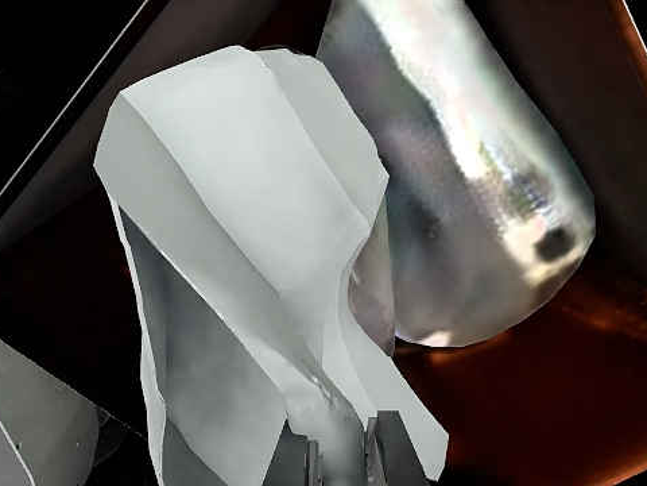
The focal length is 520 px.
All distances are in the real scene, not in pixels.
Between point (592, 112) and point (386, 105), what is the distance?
0.285 ft

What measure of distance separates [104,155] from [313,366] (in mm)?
60

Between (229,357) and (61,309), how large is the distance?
84mm

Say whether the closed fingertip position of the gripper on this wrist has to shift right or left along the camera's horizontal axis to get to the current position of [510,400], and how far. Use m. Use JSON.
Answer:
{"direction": "right", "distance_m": 0.102}

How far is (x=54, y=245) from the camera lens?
0.251 meters

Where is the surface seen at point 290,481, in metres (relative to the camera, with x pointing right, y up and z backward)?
(-0.005, -0.038, -0.085)

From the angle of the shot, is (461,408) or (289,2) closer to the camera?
(461,408)

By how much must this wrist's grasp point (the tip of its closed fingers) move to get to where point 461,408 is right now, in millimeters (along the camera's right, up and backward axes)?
(75, -51, -188)

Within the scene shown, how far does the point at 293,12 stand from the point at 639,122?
295 mm

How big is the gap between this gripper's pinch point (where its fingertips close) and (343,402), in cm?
0.9

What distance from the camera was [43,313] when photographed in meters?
0.216

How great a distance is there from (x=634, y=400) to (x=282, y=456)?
8.82 inches

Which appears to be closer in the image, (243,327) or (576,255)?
(243,327)

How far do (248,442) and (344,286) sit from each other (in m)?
0.077

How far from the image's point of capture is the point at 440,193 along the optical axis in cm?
26.9

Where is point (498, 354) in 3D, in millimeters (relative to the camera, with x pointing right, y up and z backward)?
(112, -71, -331)

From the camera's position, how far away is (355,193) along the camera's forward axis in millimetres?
163

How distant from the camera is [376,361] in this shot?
0.263m

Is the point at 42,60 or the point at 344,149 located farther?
the point at 42,60

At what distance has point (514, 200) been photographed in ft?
0.880

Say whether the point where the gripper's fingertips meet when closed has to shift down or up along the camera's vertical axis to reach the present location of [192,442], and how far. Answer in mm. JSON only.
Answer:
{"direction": "down", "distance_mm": 27}

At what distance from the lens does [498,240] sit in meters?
0.280

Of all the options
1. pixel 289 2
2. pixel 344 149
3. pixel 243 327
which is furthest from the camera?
pixel 289 2

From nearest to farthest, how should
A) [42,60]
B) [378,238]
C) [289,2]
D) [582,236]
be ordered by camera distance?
[378,238] < [582,236] < [289,2] < [42,60]

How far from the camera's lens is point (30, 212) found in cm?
20.9

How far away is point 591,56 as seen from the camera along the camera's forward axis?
0.176 meters

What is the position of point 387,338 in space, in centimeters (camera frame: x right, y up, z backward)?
(3.3, -4.9, -27.1)
